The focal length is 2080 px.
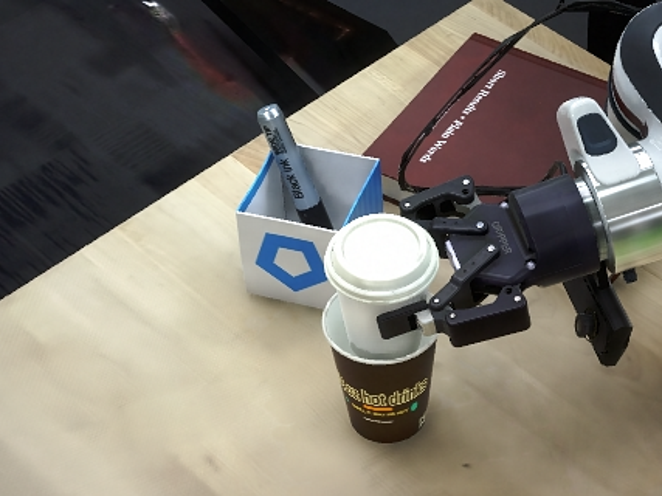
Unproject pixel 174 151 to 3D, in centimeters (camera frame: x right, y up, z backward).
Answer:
(-23.8, 14.7, -316.0)

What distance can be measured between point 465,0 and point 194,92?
0.475 metres

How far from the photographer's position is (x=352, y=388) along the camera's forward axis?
155.8 cm

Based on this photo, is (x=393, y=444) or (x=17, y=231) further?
(x=17, y=231)

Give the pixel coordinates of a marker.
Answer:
(292, 157)

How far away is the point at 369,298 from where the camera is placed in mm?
1475

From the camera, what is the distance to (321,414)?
63.94 inches

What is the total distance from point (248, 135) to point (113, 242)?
55.60 inches

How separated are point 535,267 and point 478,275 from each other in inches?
1.63

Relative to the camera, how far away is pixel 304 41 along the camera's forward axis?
3.100 meters

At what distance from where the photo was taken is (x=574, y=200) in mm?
1496

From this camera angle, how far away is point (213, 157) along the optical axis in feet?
10.319

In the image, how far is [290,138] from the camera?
5.556ft

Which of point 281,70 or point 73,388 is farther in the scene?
point 281,70

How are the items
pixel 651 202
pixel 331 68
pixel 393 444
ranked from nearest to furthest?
1. pixel 651 202
2. pixel 393 444
3. pixel 331 68

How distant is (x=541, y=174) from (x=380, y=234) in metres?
0.285

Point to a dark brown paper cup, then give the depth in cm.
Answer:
[386,403], 155.8 cm

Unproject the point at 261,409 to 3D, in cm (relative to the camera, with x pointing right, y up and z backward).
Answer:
(-5.5, -12.7, -163.1)

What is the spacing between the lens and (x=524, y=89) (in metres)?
1.822
